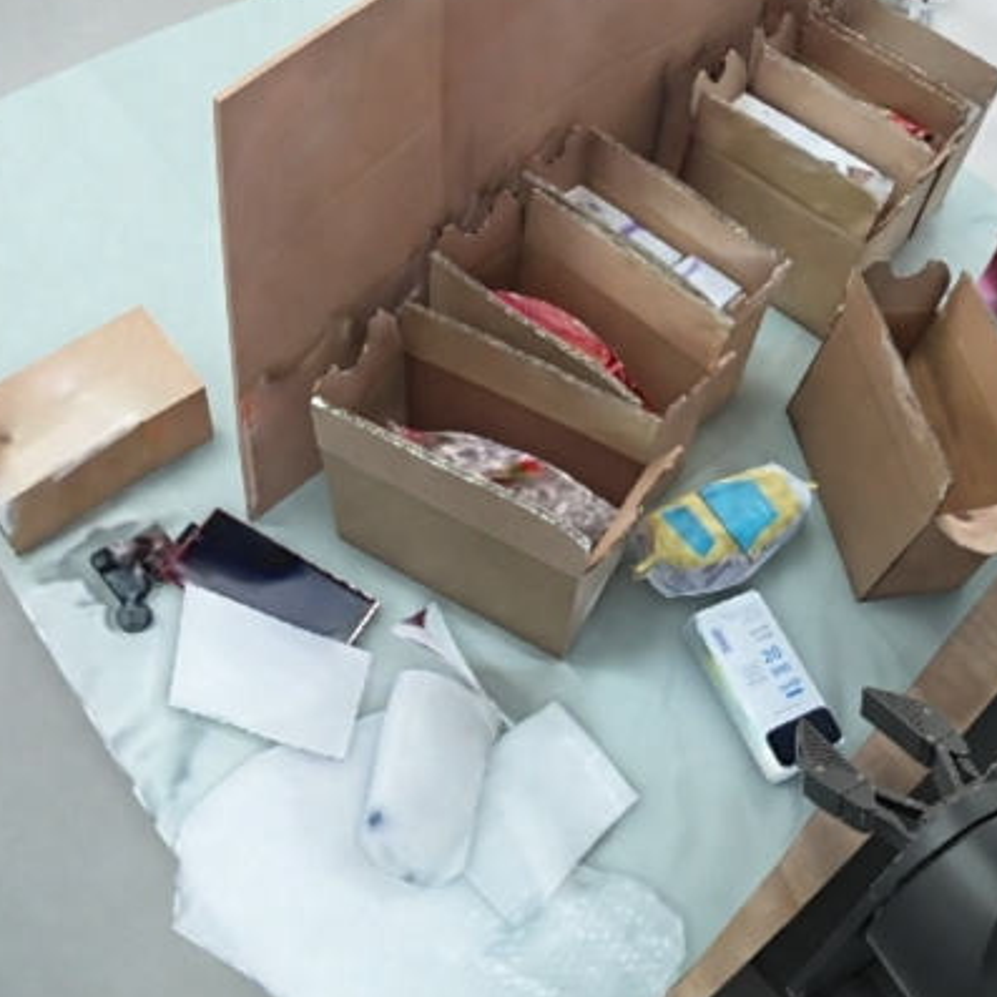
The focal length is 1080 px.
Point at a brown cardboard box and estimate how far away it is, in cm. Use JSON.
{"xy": [953, 460], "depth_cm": 92.4}
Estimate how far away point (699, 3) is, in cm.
97.4
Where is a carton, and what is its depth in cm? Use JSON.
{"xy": [443, 553], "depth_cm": 79.4}
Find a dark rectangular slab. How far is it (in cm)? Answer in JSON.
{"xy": [229, 566], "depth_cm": 83.0}
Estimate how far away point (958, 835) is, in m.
0.334
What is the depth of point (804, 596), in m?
0.907
